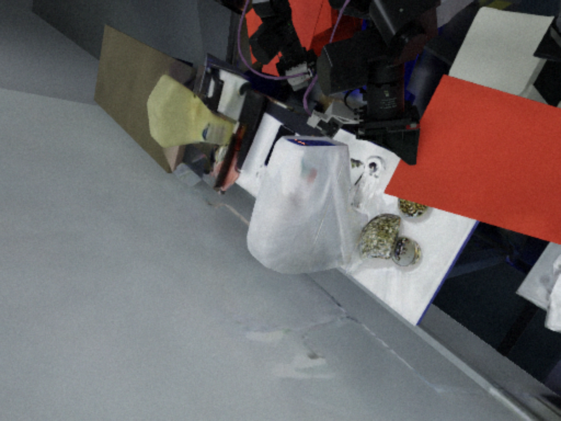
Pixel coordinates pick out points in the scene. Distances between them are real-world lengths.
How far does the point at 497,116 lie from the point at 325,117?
265 millimetres

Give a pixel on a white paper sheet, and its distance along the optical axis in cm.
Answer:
(249, 182), 154.9 cm

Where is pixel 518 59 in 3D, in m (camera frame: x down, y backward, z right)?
(-0.451, -1.126, 0.714)

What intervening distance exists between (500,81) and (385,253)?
2.145ft

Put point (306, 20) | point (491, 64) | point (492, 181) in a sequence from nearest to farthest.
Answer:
point (492, 181)
point (491, 64)
point (306, 20)

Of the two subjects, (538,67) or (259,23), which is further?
(259,23)

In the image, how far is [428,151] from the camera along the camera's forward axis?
2.082 ft

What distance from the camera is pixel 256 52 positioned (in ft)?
3.064

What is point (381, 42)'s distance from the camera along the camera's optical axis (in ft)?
1.698

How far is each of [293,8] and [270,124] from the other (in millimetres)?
423

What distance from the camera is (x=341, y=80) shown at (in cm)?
53.0

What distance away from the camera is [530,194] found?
2.140 ft

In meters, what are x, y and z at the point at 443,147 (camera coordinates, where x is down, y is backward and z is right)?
(-0.105, -0.626, 0.271)

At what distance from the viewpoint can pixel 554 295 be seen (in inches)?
33.44

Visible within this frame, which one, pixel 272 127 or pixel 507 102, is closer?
pixel 507 102

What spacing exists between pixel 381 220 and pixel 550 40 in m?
0.559

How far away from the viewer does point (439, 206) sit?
0.696 m

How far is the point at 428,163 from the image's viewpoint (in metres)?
0.648

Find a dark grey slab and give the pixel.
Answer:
(254, 111)
